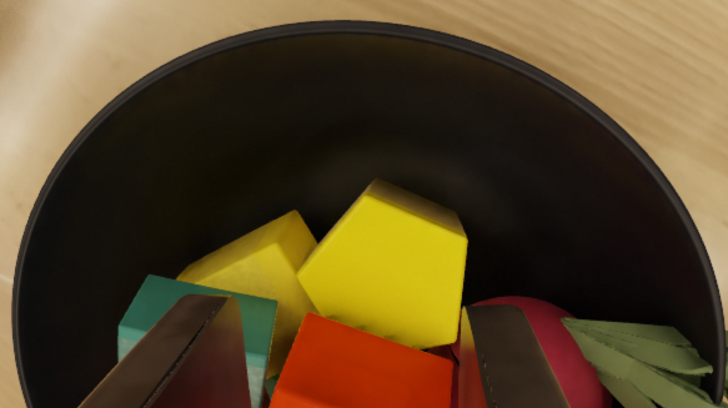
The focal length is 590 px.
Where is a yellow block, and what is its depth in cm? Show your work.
Location: (395, 248)
Edges: (324, 236), (462, 294)
Size in pixels = √((462 − 324)² + (294 − 236)²) = 150 px
True size ≈ 3.4 cm
Depth = focal length × true size ÷ size in pixels = 590 × 3.4 ÷ 150 = 13.4 cm
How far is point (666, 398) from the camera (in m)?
0.119
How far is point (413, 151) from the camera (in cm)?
16.3
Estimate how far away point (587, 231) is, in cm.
14.9
